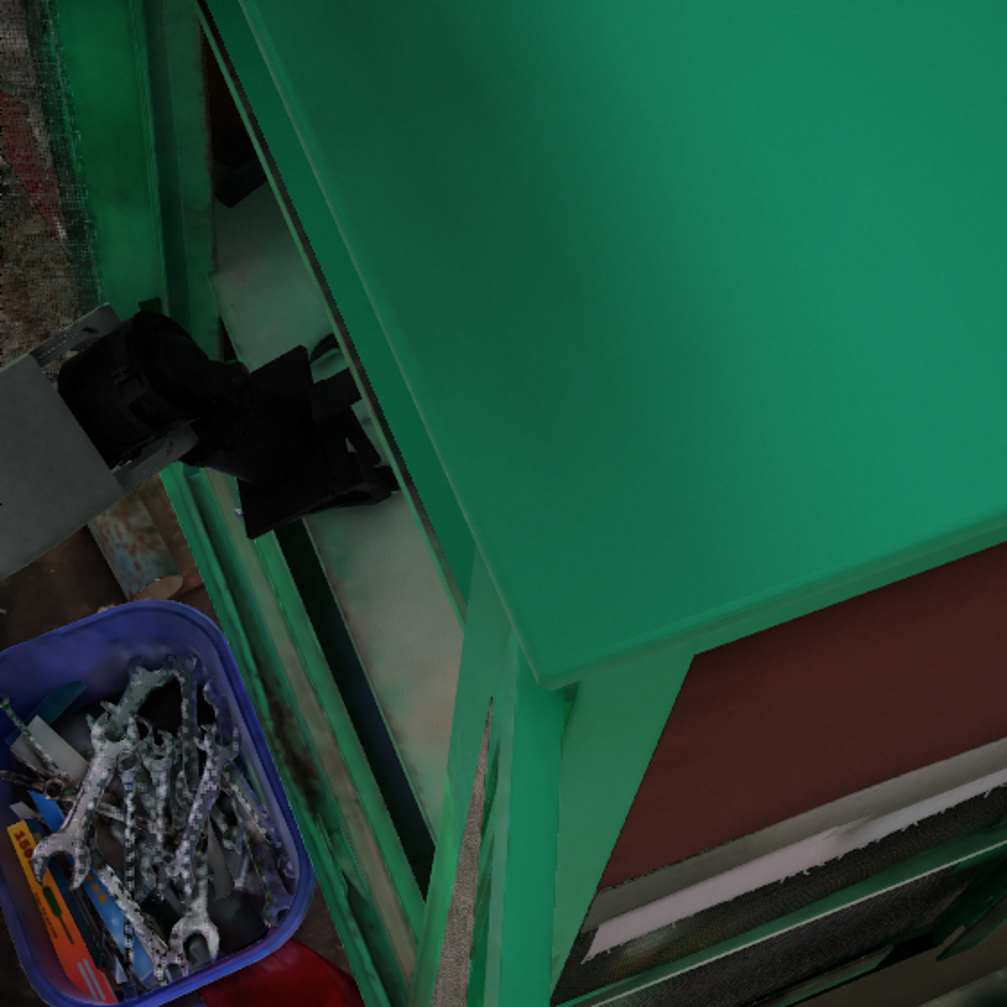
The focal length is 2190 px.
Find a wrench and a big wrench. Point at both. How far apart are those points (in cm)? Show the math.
Wrench: at (122, 898), depth ≈ 166.3 cm
Big wrench: at (99, 776), depth ≈ 168.6 cm
Difference in the image plane ≈ 9.3 cm
Depth difference = 168.6 - 166.3 = 2.3 cm
Total distance = √(difference in the image plane² + depth difference²) = √(9.3² + 2.3²) = 9.6 cm
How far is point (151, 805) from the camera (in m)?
1.71
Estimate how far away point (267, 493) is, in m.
1.31
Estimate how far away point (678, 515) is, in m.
0.67
